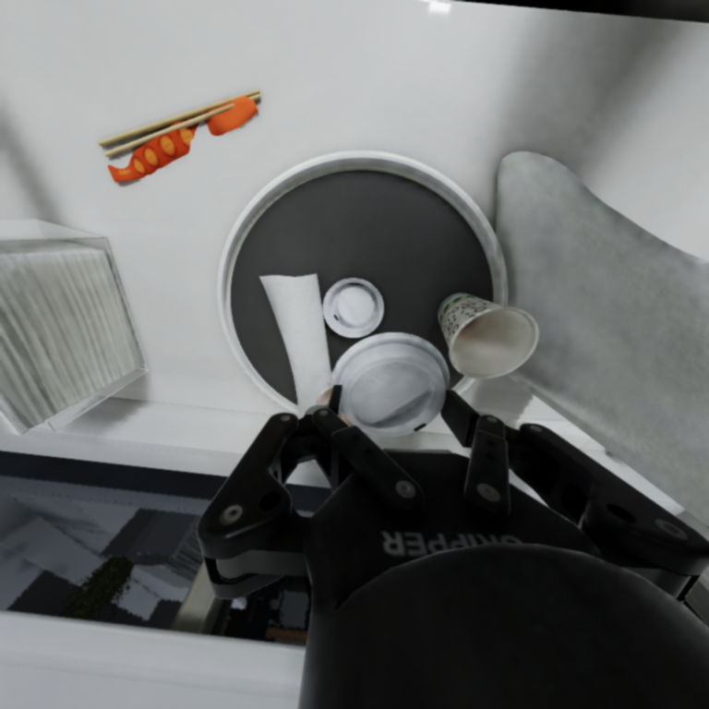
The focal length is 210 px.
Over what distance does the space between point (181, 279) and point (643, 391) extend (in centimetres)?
59.1

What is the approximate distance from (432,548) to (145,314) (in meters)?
0.540

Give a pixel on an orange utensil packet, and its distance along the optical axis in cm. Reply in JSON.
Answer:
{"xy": [159, 146], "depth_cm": 26.5}

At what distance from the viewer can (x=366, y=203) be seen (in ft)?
0.877

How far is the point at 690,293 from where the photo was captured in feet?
0.506

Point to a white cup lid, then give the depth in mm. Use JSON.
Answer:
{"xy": [347, 312], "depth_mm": 336}

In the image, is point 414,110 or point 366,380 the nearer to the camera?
point 366,380

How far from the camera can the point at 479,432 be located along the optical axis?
0.094 metres

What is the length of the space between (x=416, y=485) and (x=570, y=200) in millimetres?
297

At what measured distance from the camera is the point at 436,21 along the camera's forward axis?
0.208 meters

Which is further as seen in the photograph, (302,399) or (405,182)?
(302,399)

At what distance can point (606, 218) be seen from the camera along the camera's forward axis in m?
0.186

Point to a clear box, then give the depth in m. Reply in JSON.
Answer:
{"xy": [42, 234], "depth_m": 0.277}

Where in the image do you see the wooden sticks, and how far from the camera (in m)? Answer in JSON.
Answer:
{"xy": [189, 114], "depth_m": 0.249}

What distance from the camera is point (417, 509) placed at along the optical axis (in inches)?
2.38

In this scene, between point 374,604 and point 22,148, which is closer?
point 374,604

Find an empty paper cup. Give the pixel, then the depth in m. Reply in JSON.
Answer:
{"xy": [474, 324], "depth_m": 0.326}

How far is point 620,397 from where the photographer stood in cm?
20.7

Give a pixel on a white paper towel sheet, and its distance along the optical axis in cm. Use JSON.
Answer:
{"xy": [307, 327], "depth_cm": 31.0}

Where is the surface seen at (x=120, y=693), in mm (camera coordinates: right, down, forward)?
(-266, 386, 242)

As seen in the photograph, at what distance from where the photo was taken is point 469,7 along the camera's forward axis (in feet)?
0.665

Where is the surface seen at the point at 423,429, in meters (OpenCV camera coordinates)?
(0.161, 0.176, 0.499)

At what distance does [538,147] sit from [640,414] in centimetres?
30.4
